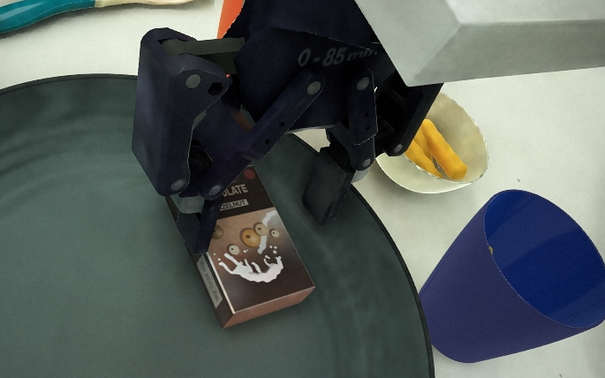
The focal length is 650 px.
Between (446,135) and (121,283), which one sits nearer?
(121,283)

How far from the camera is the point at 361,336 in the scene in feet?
1.082

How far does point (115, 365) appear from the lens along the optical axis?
0.886 ft

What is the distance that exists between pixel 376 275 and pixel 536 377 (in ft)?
0.408

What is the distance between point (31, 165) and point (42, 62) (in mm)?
78

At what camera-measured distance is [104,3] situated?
39.0cm

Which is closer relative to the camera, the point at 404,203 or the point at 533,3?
the point at 533,3

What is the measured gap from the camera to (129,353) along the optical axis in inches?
10.84

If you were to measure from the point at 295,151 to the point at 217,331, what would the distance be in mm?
108

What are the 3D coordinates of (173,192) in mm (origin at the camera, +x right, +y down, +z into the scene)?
(-50, 2, 249)

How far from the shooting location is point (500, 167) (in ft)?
1.593

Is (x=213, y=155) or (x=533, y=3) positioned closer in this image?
(x=533, y=3)

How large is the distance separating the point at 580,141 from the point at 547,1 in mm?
451

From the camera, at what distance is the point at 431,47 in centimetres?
13.5

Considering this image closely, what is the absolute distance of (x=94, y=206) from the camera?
30.8cm

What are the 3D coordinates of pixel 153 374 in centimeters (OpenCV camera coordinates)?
(-6.4, 7.9, 27.5)

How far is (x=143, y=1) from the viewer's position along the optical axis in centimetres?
41.0

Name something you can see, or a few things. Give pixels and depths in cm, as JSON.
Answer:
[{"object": "slotted spoon", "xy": [31, 12], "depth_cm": 35.7}, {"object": "toy fry", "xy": [433, 140], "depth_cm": 42.3}, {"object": "blue cup", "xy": [524, 276], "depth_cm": 36.9}]
